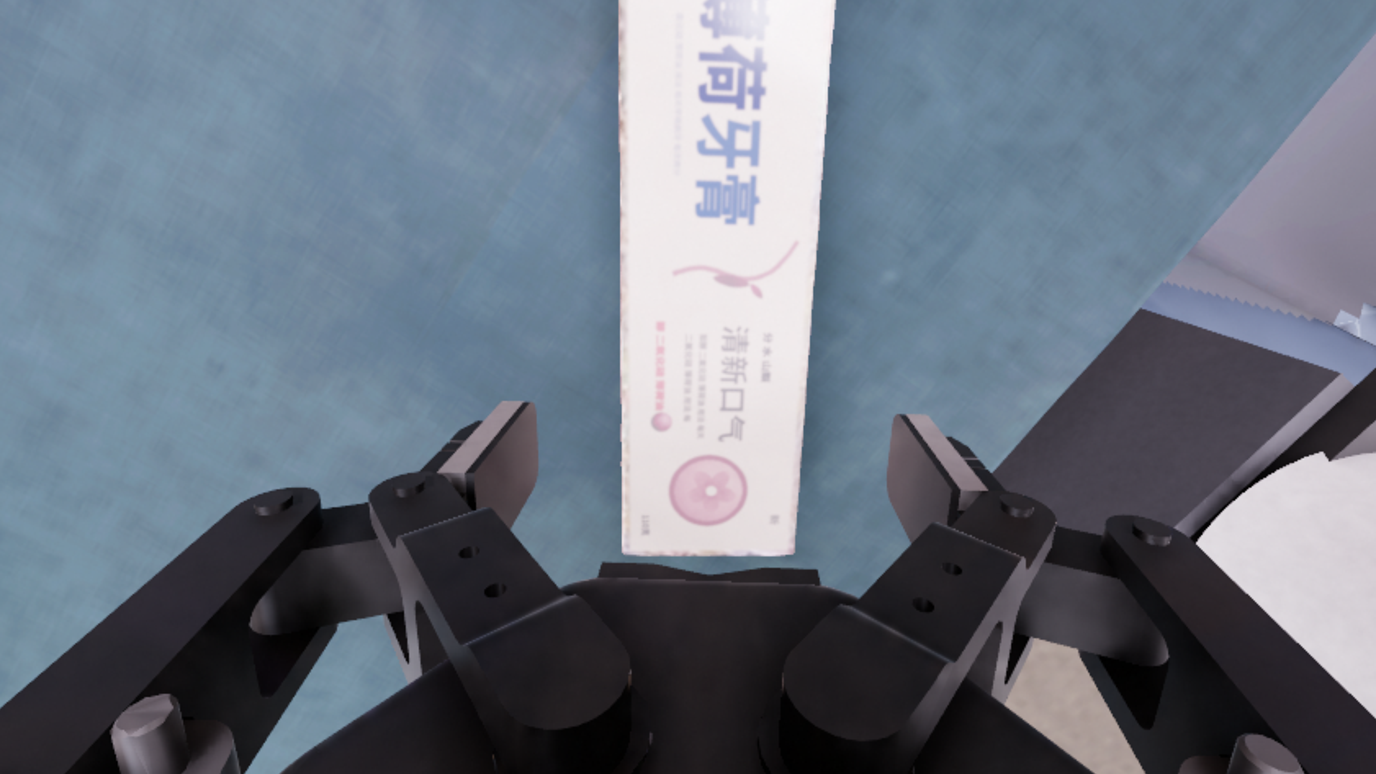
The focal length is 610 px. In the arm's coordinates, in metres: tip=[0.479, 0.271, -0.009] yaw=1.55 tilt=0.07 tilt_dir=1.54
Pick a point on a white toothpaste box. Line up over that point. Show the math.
White toothpaste box: at (694, 463)
Going straight down, the gripper lands at: (706, 374)
Error right in the picture ≈ -0.003 m
Error up in the picture ≈ -0.032 m
Picture right, in the arm's axes = (cos(yaw), sin(yaw)) = (cos(1.55), sin(1.55)) = (0.021, 1.000)
Picture up, in the arm's axes = (-sin(yaw), cos(yaw)) = (-1.000, 0.021)
Move = error right × picture right + error up × picture up = -0.003 × (0.021, 1.000) + (-0.032) × (-1.000, 0.021) = (0.032, -0.004) m
Target = tip + move = (0.479, 0.271) + (0.032, -0.004) = (0.511, 0.267) m
Distance to move = √(0.032² + (-0.004)²) = 0.032 m
Lined up before the move (within 0.02 m)? 0.032 ≥ 0.02, so no
